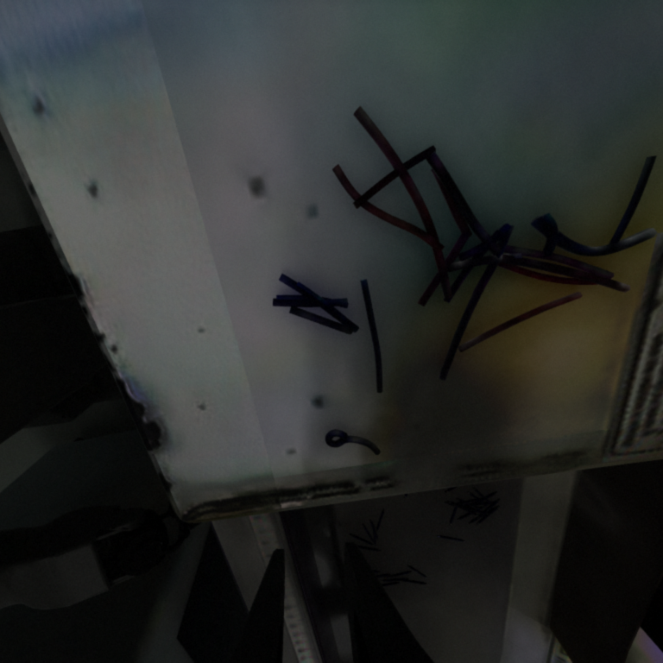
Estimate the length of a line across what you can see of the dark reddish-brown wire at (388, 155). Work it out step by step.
True size ≈ 3.7 cm
Endpoints: (358, 107), (437, 234)
Size in the image = √((437 - 358)² + (234 - 107)²) = 150 px
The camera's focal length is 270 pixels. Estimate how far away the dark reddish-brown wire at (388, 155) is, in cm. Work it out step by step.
Depth = focal length × true size / size in the image = 270 × 3.7 / 150 = 6.7 cm
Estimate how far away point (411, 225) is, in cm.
7.4
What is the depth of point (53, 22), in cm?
6.2
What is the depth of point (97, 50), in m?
0.064
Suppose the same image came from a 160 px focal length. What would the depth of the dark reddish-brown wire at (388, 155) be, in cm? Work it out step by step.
Depth = focal length × true size / size in the image = 160 × 3.7 / 150 = 3.9 cm
